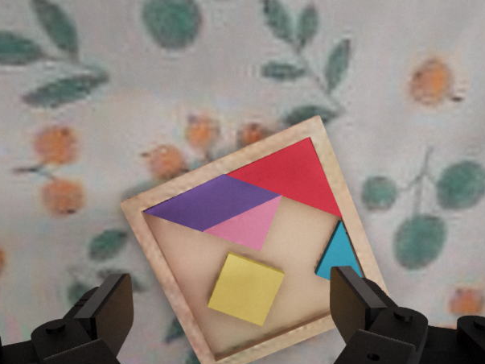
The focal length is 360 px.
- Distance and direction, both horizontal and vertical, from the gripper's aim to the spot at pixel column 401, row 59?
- Right 93mm and up 102mm
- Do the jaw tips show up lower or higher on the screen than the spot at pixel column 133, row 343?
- Higher
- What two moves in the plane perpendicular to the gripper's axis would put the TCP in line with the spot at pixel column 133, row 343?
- Left 61mm and down 66mm
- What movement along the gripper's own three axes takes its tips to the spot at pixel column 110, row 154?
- Left 67mm, up 50mm and forward 66mm
